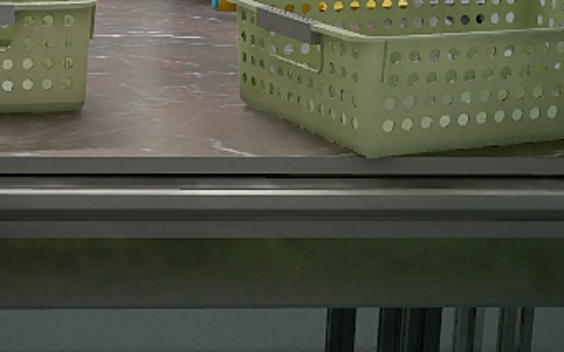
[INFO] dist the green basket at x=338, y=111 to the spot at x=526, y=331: 1.23 meters
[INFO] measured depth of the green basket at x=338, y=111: 1.04 meters
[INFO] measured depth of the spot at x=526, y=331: 2.20 meters
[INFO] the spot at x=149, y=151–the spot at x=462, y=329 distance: 1.49 meters
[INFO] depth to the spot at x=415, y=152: 1.05 meters
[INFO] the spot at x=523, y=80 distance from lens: 1.06 meters
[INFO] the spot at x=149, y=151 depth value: 1.03 meters
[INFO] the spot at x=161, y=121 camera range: 1.11 meters
